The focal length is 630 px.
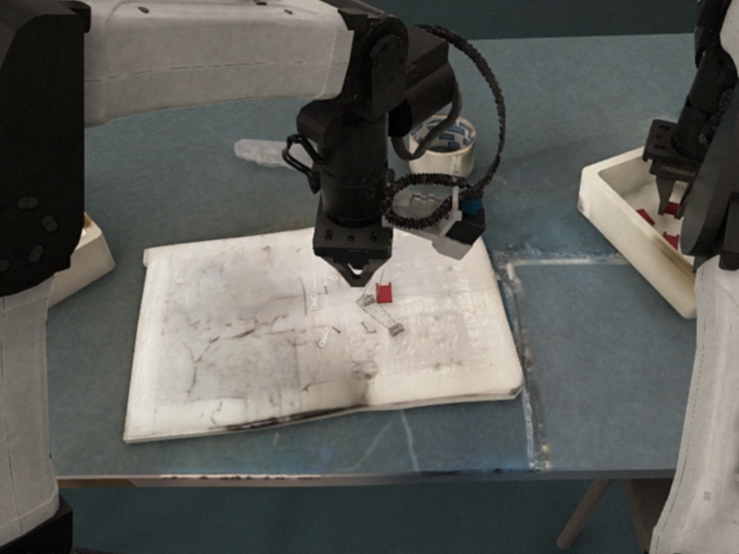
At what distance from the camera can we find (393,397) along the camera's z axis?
608mm

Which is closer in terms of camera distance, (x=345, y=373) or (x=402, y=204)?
(x=402, y=204)

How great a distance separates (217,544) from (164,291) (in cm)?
76.8

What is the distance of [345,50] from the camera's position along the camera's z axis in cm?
38.5

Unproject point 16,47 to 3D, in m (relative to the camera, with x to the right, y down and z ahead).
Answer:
(-0.129, -0.084, 0.231)

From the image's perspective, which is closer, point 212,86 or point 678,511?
point 212,86

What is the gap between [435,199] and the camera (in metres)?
0.54

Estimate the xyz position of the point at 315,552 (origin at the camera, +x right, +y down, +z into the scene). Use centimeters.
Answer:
(-10.6, 54.6, 125.3)

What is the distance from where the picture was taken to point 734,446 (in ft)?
1.20

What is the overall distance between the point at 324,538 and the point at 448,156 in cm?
85.8

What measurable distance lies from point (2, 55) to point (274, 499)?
1222mm

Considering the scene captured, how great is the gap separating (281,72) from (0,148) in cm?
16.4

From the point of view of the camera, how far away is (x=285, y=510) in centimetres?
130.8

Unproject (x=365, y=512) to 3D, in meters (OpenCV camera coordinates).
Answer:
(-0.007, 0.483, 1.297)

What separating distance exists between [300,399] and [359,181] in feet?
0.77

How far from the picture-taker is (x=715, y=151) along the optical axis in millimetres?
408

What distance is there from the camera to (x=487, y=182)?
516 mm

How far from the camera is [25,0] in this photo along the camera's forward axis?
0.788ft

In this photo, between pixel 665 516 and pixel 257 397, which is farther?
pixel 257 397

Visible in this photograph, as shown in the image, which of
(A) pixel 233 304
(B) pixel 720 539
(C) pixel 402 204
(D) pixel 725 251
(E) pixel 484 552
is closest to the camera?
(B) pixel 720 539

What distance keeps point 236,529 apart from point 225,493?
0.08 m

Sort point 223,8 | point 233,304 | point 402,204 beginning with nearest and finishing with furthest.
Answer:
point 223,8
point 402,204
point 233,304

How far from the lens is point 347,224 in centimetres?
53.2
